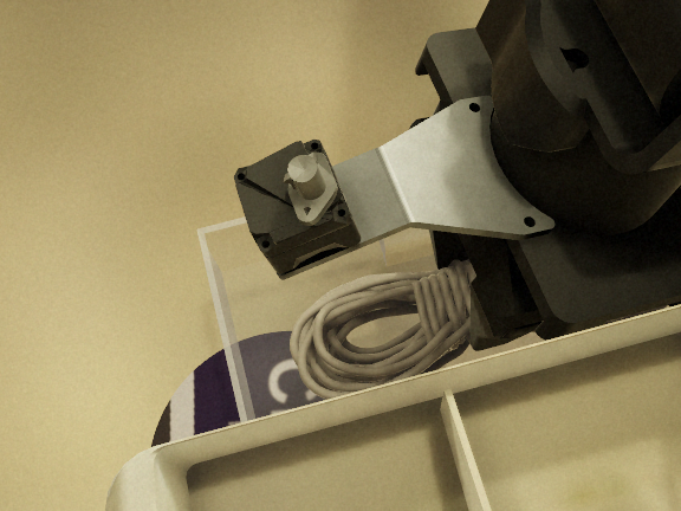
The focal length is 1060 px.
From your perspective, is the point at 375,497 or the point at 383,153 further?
the point at 383,153

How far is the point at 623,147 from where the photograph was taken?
0.829 feet

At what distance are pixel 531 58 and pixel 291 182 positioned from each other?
0.223 feet

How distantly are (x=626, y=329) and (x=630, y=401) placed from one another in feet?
0.087

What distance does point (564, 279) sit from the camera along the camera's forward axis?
29.1 centimetres

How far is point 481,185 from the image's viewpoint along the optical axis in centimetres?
29.7

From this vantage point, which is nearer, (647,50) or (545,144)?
(647,50)

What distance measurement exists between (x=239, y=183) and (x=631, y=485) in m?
0.123

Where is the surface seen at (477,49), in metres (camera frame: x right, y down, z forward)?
(0.042, -0.064, 0.326)

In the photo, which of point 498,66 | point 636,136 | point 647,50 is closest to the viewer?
point 647,50

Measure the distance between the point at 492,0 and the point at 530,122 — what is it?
0.040 m

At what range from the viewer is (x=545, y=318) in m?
0.289

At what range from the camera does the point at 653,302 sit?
0.965ft

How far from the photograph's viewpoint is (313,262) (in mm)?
287

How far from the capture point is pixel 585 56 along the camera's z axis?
0.871 ft

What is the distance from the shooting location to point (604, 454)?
23.9 centimetres

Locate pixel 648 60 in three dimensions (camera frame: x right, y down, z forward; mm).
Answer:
(69, -43, 234)

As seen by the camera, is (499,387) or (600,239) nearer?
(499,387)

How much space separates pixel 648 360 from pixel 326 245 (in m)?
0.088

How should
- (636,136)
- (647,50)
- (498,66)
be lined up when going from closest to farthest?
(647,50), (636,136), (498,66)

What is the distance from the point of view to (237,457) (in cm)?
24.4

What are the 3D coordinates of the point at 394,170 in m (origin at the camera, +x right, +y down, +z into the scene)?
(0.015, -0.023, 0.292)

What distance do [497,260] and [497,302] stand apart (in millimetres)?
12
